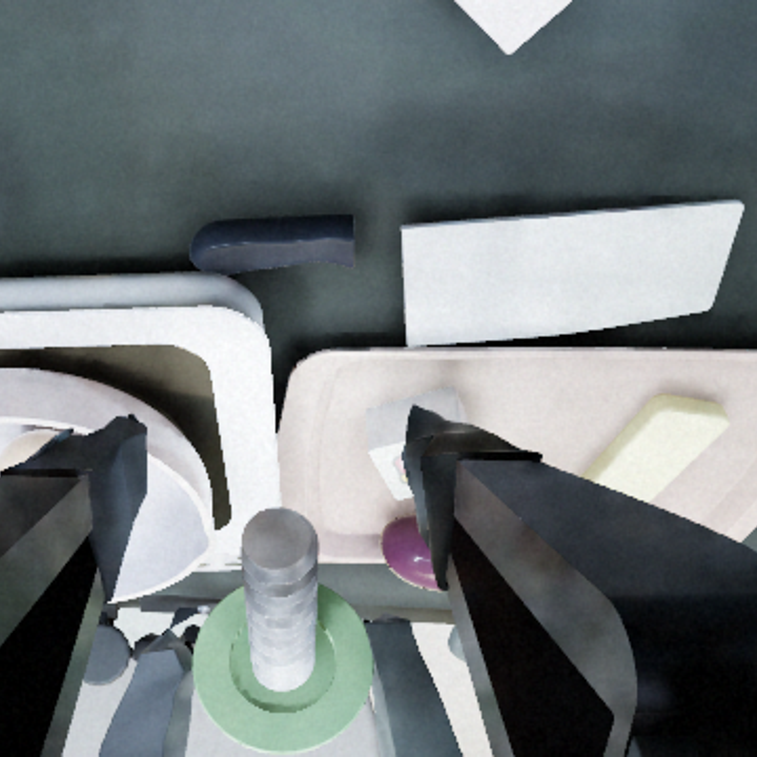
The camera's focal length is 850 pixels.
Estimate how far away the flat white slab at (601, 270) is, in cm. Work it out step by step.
Physical size ~ 10.8 cm
Edge pixels: (404, 286), (725, 261)
Size in pixels = sqrt((725 - 404)**2 + (286 - 261)**2) = 322 px
Depth = focal length * physical size / size in pixels = 850 * 10.8 / 322 = 28.5 cm
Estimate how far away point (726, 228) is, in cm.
27.3
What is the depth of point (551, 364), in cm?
32.2
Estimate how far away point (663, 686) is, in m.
0.070
